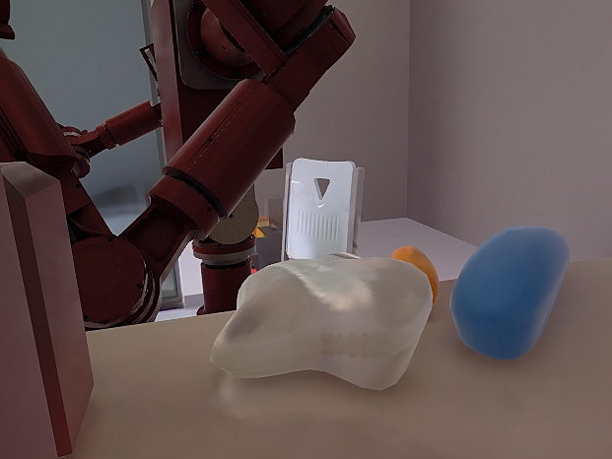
Input: More than 1 meter between the camera and the white slotted board near 304,237?
Output: Yes.
Input: More than 0.3 meters between the camera and the white plastic bag near 285,305?
Output: No.
Input: More than 0.3 meters between the camera and pixel 51,270?
Output: No.
Input: More than 0.55 meters between the camera and pixel 277,113?
Output: No.
Input: More than 0.2 meters between the camera and pixel 17,116?
Output: Yes.
Input: More than 0.7 meters between the camera and pixel 209,126?
Output: No.
Input: What distance separates pixel 1,138 from the camera? Reply in plain English.
Output: Its depth is about 0.315 meters.
Input: I'd like the distance from the camera to pixel 330,229. Reply in plain English.
Output: 1.698 meters, roughly.
